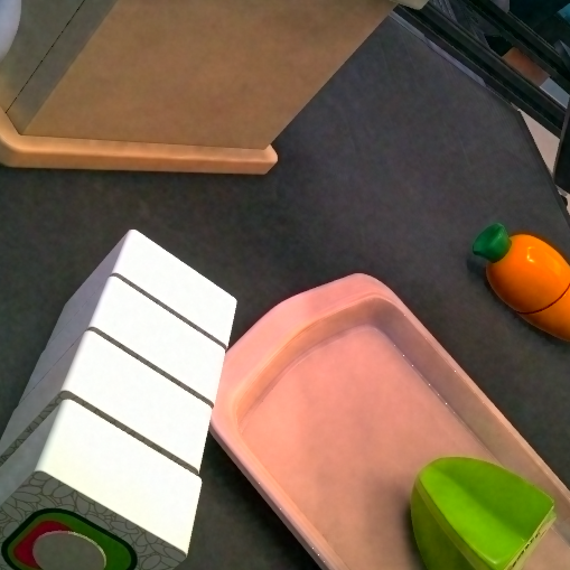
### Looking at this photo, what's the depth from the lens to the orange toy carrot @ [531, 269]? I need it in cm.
roughly 48.9 centimeters

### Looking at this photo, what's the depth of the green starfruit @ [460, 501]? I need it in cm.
roughly 30.4 centimeters

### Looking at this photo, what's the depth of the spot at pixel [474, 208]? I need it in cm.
roughly 57.4 centimeters

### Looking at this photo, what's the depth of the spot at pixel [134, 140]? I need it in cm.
roughly 34.6 centimeters

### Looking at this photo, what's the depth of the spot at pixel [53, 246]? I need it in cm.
roughly 29.6 centimeters

